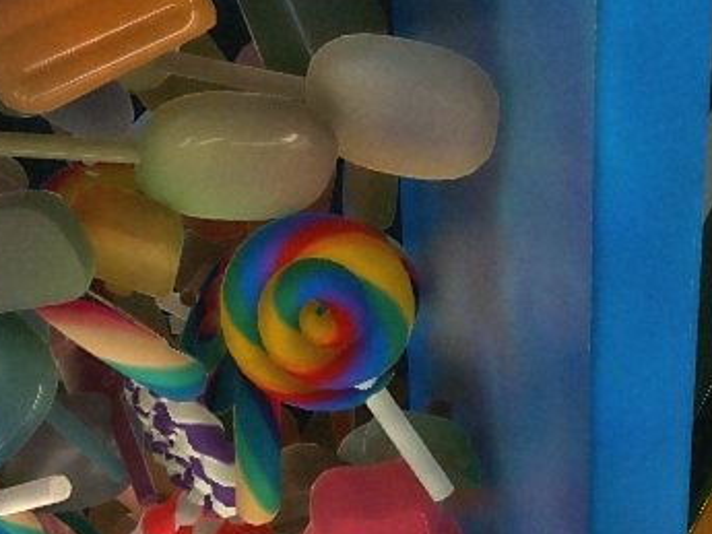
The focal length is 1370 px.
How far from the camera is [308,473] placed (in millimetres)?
193

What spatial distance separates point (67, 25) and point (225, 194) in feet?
0.089

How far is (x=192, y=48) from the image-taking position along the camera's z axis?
8.34 inches

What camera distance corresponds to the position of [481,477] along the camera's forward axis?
0.197 meters

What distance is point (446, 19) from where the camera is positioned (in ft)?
0.621

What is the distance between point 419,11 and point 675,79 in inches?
3.41

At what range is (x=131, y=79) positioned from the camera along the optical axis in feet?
0.612

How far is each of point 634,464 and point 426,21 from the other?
0.286 feet

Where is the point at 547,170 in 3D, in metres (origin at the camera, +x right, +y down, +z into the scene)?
(0.020, -0.010, 0.145)

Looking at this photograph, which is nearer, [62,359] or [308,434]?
[62,359]

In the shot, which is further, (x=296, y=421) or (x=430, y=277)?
(x=296, y=421)

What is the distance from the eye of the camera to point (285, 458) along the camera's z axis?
7.71 inches

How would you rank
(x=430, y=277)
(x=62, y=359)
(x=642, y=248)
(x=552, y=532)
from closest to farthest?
(x=642, y=248)
(x=552, y=532)
(x=62, y=359)
(x=430, y=277)

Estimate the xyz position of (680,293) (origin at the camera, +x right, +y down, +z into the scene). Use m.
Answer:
(0.032, 0.003, 0.134)

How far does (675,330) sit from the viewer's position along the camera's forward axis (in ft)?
0.445

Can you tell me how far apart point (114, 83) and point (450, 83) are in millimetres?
47

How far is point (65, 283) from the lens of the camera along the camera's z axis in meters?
0.164
